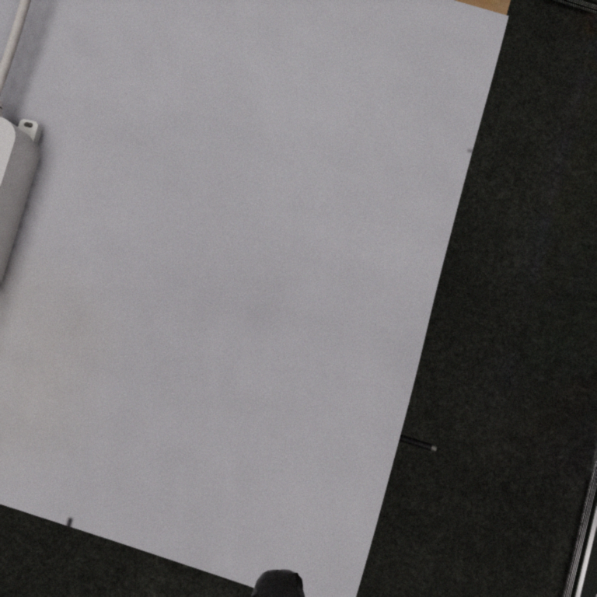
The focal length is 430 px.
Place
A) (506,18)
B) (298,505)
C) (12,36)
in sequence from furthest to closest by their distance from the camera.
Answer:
(506,18), (12,36), (298,505)

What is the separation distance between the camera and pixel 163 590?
92.9cm

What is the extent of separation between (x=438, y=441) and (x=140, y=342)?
0.827m

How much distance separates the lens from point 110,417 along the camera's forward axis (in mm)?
329

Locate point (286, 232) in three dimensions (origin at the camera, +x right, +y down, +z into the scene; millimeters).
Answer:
(-10, -53, 349)

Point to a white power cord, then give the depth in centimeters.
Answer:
[22, 13], 34.6 centimeters

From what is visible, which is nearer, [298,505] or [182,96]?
[298,505]

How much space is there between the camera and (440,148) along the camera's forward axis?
361 mm

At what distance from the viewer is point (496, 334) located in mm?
1008

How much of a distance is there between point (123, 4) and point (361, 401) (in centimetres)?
38.8

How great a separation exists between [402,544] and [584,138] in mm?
1058

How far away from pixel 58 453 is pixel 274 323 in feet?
0.617

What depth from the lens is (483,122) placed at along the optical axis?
107.2 centimetres

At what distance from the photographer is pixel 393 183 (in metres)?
0.356

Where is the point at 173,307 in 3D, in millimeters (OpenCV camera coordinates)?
(-98, 7, 340)

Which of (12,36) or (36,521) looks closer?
(12,36)

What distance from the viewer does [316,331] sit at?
33.9 centimetres

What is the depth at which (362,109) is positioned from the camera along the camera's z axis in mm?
363
